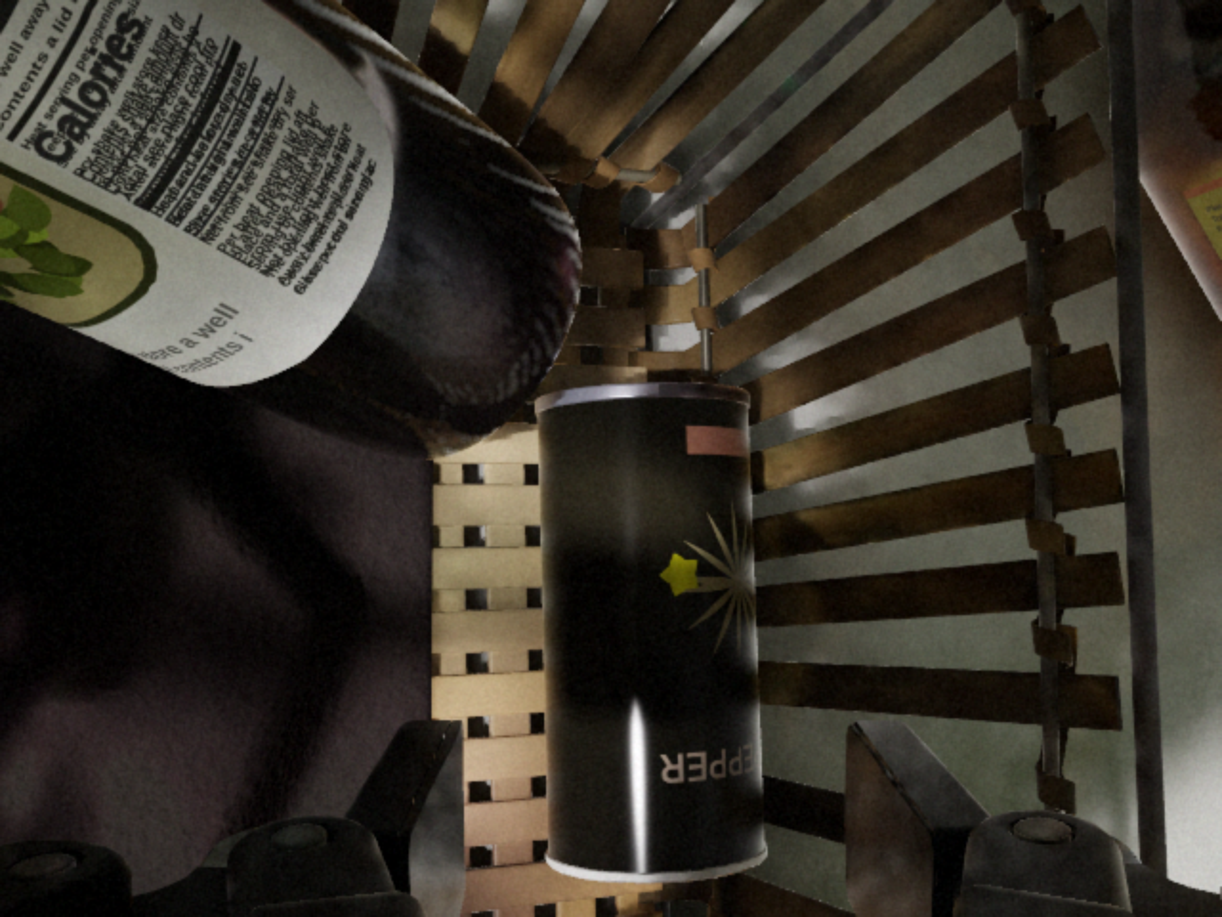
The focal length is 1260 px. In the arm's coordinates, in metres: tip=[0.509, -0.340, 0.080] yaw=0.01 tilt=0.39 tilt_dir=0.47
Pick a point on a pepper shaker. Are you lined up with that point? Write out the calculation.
Pepper shaker: pixel (657, 631)
Going straight down, the gripper lands at: (455, 708)
Gap right in the image: about 0.027 m
Gap up in the image: about 0.017 m
Image right, in the arm's axes = (cos(yaw), sin(yaw)) = (cos(0.01), sin(0.01)) = (1.000, 0.010)
Image up, in the arm's axes = (-sin(yaw), cos(yaw)) = (-0.010, 1.000)
Move = gap right * image right + gap up * image up = 0.027 * (1.000, 0.010) + 0.017 * (-0.010, 1.000) = (0.027, 0.017) m
Target = tip + move = (0.509, -0.340) + (0.027, 0.017) = (0.536, -0.323) m
Distance to move = sqrt(0.027^2 + 0.017^2) = 0.032 m
Lined up (within 0.02 m)? 0.032 >= 0.02, so no
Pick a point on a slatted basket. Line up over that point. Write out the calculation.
Slatted basket: pixel (629, 60)
Going straight down, the gripper lands at: (455, 708)
Gap right in the image: about 0.023 m
Gap up in the image: about 0.123 m
Image right, in the arm's axes = (cos(yaw), sin(yaw)) = (cos(0.01), sin(0.01)) = (1.000, 0.010)
Image up, in the arm's axes = (-sin(yaw), cos(yaw)) = (-0.010, 1.000)
Move = gap right * image right + gap up * image up = 0.023 * (1.000, 0.010) + 0.123 * (-0.010, 1.000) = (0.022, 0.123) m
Target = tip + move = (0.509, -0.340) + (0.022, 0.123) = (0.531, -0.217) m
Distance to move = sqrt(0.022^2 + 0.123^2) = 0.125 m
Already lined up (within 0.02 m)? 0.125 >= 0.02, so no
